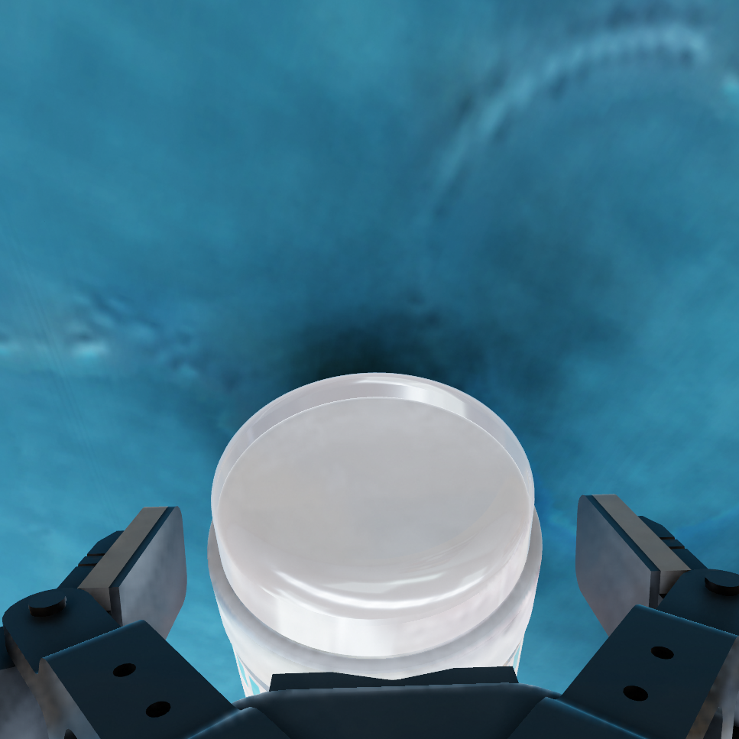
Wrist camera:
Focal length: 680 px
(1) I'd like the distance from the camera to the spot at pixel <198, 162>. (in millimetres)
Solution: Depth: 135 millimetres.
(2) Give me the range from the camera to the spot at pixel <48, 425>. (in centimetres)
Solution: 17.2 centimetres or so.
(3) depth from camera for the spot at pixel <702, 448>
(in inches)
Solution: 7.3 inches, roughly.
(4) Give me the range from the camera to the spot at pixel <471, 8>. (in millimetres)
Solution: Maybe 121 millimetres.
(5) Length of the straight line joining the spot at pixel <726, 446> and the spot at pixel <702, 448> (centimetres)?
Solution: It comes to 0.7 centimetres.
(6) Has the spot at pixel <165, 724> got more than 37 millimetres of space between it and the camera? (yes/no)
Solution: yes
